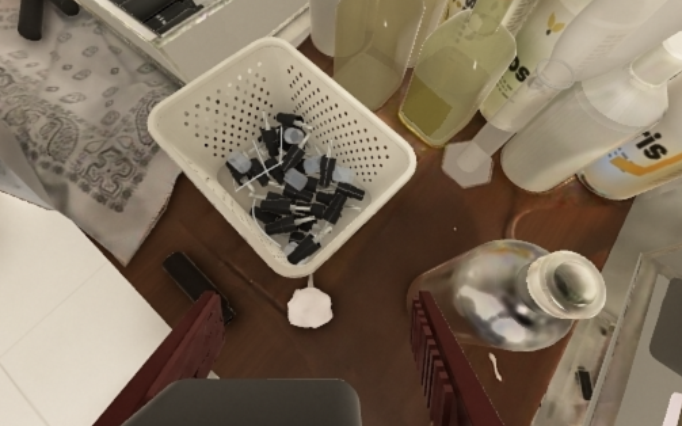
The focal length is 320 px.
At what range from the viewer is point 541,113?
31.2 centimetres

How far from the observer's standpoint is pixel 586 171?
0.370m

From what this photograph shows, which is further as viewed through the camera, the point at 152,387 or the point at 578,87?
the point at 578,87

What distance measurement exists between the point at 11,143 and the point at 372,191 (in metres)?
0.397

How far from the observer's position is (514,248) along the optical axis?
0.620ft

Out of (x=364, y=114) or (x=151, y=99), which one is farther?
(x=151, y=99)

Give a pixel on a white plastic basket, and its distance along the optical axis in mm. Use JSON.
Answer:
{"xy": [404, 159], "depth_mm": 275}

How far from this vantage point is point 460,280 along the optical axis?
0.204 metres

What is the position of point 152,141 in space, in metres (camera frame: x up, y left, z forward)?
(0.083, 0.215, 0.359)

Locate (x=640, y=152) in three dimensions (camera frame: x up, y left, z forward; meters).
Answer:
(0.062, -0.296, 0.308)

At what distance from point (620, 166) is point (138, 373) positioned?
0.438m

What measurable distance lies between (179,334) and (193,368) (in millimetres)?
11

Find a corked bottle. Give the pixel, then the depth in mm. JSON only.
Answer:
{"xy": [374, 41], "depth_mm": 305}

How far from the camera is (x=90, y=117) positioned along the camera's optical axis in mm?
370

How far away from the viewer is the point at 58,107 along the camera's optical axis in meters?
0.365

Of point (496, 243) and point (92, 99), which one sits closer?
point (496, 243)

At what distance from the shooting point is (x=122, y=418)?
7.3 centimetres

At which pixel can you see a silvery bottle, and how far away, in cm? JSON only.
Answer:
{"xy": [522, 278], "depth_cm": 17.3}

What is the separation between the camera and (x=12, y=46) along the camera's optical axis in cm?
41.0

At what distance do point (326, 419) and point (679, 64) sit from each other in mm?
327
